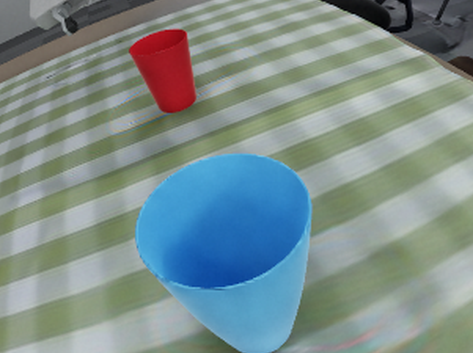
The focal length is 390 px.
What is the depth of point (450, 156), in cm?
30.0
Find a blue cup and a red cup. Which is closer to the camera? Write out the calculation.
Blue cup: pixel (205, 225), depth ≈ 20.8 cm
Red cup: pixel (172, 82), depth ≈ 41.5 cm
Comparison: 20.8 < 41.5
Closer to the camera: blue cup
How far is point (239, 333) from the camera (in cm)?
16.9
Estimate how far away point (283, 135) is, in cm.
37.3
